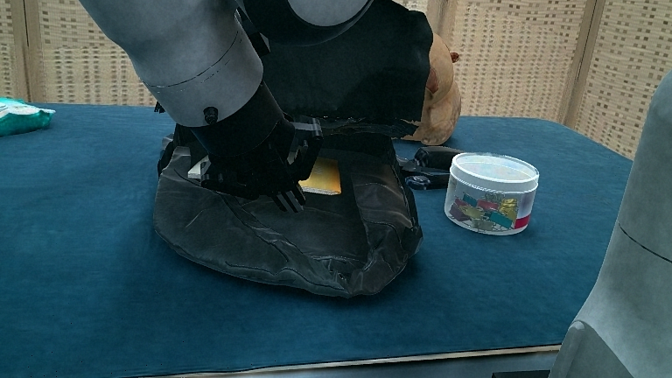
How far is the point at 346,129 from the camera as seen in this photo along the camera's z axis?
0.82 metres

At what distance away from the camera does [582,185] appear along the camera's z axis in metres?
0.89

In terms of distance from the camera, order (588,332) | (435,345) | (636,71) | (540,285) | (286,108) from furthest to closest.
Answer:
(636,71)
(286,108)
(540,285)
(435,345)
(588,332)

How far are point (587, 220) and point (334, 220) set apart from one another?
0.33 meters

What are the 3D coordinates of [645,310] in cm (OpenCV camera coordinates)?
(16.5, 6.5, 32.6)

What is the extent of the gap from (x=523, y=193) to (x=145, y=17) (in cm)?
45.2

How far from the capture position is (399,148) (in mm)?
972

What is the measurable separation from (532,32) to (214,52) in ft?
4.00

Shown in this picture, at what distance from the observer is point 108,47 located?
1.45m

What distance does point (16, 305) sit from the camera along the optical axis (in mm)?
487

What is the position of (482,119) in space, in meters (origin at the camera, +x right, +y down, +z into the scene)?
(0.288, -0.137, 1.198)

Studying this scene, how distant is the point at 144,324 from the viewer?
0.48 meters

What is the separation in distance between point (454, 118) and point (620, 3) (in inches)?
30.43

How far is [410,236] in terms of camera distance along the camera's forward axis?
1.878 ft

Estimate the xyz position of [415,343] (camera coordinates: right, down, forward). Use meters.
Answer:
(0.064, 0.124, 0.490)

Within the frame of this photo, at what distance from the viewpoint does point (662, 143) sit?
1.030ft

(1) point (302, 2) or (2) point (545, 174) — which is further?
(2) point (545, 174)

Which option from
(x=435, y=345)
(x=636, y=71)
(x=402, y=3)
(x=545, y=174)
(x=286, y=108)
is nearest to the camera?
(x=435, y=345)

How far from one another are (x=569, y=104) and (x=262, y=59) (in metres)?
1.22

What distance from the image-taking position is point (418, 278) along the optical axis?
588 millimetres

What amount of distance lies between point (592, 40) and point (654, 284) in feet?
4.59

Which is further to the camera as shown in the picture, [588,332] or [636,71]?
[636,71]

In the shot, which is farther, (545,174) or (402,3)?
(402,3)
